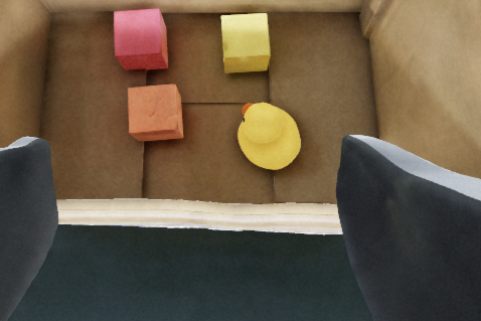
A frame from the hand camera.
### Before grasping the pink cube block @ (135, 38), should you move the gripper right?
no

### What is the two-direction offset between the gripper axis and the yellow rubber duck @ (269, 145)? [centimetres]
To line the gripper up with the yellow rubber duck @ (269, 145) in its own frame, it should move 3.6 centimetres right and 7.4 centimetres down.

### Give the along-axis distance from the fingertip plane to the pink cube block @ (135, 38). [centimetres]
The approach depth from the fingertips to the pink cube block @ (135, 38) is about 23.7 centimetres.

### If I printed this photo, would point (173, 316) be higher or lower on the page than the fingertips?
In the photo, point (173, 316) appears lower than the fingertips.

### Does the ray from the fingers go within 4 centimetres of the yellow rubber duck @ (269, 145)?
no

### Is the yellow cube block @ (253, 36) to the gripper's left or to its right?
With respect to the fingers, the yellow cube block @ (253, 36) is located on the right.

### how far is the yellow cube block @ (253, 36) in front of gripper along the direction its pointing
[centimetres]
The along-axis distance from the fingertips to the yellow cube block @ (253, 36) works out to 23.7 centimetres.

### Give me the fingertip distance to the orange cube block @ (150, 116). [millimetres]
The orange cube block @ (150, 116) is located 218 millimetres from the end effector's fingertips.

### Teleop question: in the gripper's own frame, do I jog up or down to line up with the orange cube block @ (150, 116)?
For pointing at the orange cube block @ (150, 116), the required vertical shift in the gripper frame is down.

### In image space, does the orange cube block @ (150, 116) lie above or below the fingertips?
In the photo, the orange cube block @ (150, 116) is above the fingertips.

